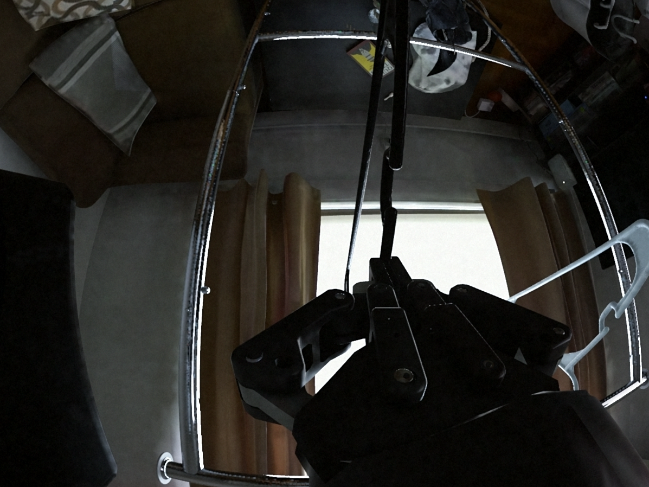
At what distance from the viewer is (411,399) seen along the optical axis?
0.062 meters

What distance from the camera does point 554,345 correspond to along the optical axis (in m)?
0.074

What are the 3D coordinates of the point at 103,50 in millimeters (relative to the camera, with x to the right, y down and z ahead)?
(-848, -737, 690)

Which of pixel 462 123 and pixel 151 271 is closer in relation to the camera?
pixel 151 271

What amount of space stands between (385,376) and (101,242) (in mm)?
1963

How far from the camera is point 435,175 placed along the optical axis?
153.8 cm

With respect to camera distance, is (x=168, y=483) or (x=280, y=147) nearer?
(x=168, y=483)

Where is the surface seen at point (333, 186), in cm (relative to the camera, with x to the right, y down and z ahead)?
(4.6, -28.8, 143.1)

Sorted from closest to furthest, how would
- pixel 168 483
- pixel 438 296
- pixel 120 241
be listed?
pixel 438 296 < pixel 168 483 < pixel 120 241

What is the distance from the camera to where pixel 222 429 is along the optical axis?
0.879m

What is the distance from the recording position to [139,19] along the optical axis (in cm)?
68.1

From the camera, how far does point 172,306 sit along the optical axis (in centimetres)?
127.4

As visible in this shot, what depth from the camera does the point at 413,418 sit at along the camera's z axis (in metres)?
0.059

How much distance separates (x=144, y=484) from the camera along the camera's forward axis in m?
0.890

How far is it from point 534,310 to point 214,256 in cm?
148.0

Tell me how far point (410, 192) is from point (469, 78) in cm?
64.6

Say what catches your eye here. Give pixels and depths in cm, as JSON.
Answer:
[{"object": "black hanger", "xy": [392, 8], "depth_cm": 10.7}, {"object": "grey striped pillow", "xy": [99, 89], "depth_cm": 79.0}, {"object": "white hanger", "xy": [646, 251], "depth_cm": 13.9}, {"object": "chrome clothes rack", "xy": [192, 431], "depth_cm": 23.5}]

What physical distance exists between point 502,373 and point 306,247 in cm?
108.7
